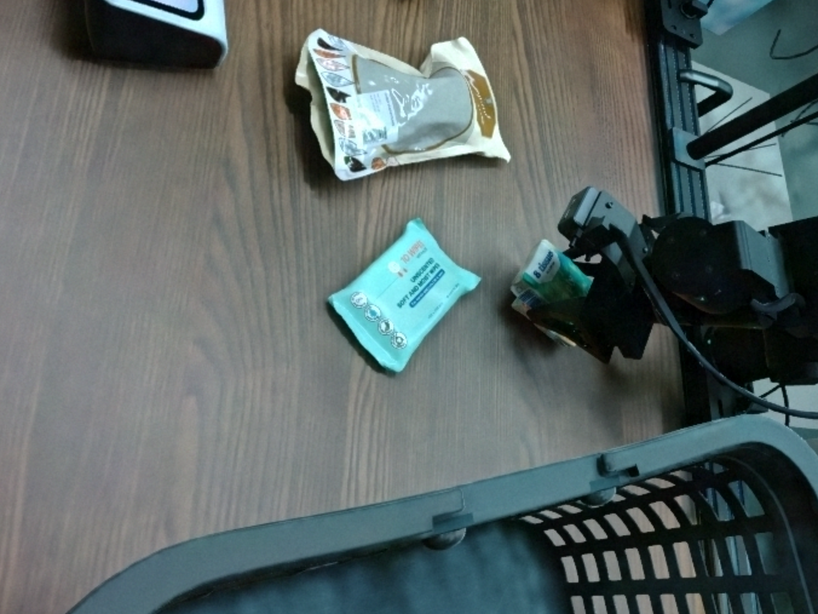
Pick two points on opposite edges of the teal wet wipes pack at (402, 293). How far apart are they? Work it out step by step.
Physical size ≈ 7.3 cm
Endpoints: (372, 264), (434, 325)
Apparent size = √((434 − 372)² + (325 − 264)²) = 87 px
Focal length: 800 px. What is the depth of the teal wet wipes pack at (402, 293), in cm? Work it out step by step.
Depth = focal length × physical size ÷ apparent size = 800 × 7.3 ÷ 87 = 67.1 cm
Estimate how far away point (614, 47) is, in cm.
98.0
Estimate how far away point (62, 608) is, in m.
0.476
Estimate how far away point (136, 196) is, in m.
0.588
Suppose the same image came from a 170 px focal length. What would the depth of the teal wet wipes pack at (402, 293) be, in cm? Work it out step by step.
Depth = focal length × physical size ÷ apparent size = 170 × 7.3 ÷ 87 = 14.3 cm
